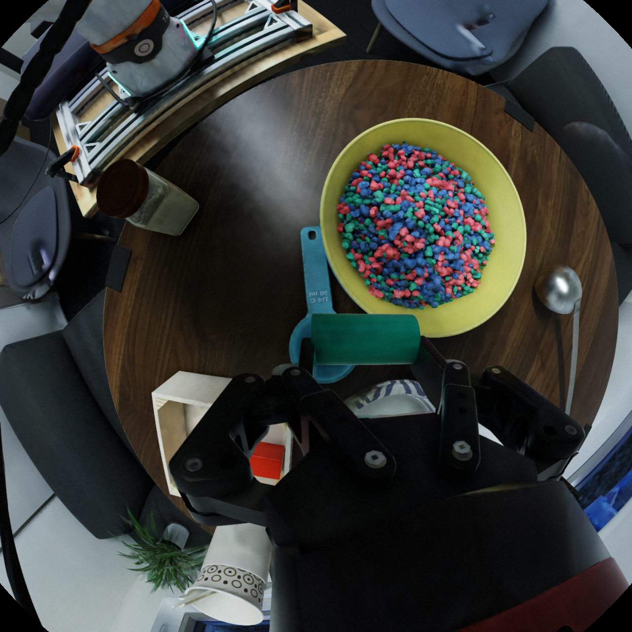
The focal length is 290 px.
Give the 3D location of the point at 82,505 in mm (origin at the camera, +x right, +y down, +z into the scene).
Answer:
(-953, 772, 696)

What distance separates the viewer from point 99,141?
0.369 metres

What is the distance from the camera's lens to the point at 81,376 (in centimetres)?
96.0

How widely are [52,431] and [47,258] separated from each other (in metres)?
0.740

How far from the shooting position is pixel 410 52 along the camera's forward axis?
110.5 cm

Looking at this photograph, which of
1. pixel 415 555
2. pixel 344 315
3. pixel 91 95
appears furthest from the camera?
pixel 91 95

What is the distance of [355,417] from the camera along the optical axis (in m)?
0.083

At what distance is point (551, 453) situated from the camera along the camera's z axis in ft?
0.214

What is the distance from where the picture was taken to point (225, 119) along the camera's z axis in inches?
9.58

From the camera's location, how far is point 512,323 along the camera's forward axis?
0.914 feet

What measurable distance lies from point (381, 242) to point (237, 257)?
5.45 inches

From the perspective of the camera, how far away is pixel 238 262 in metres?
0.268

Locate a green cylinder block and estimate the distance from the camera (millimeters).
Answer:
(383,341), 149 millimeters

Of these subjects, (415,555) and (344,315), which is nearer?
(415,555)

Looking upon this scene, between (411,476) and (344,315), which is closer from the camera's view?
(411,476)

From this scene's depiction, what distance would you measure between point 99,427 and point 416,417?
4.435ft

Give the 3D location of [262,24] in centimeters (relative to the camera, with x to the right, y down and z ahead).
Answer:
(-10.3, -56.0, 33.6)

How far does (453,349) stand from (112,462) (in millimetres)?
1312
